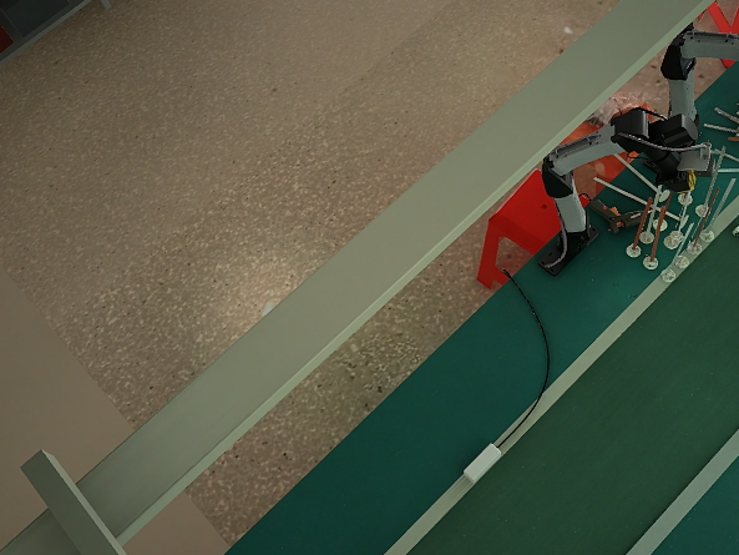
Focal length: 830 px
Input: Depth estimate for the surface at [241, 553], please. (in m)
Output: 2.16
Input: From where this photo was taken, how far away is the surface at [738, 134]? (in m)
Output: 2.45
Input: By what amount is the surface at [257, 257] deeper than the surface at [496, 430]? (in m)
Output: 1.23
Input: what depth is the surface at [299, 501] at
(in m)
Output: 2.19
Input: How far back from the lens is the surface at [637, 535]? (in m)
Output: 2.03
